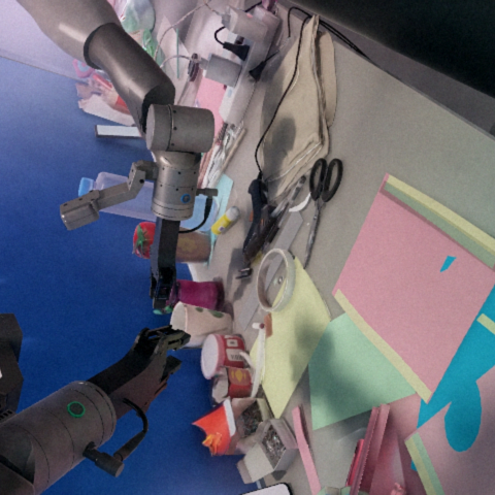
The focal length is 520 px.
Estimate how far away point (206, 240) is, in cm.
95.6
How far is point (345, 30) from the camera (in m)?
2.092
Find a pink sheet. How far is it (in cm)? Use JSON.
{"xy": [444, 304], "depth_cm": 45.7}
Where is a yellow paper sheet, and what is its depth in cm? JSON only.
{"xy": [293, 327], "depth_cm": 66.6}
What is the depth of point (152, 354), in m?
0.505
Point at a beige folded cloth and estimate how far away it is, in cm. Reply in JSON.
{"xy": [314, 118], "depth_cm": 69.4}
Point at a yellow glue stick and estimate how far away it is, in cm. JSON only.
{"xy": [225, 221], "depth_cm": 87.8}
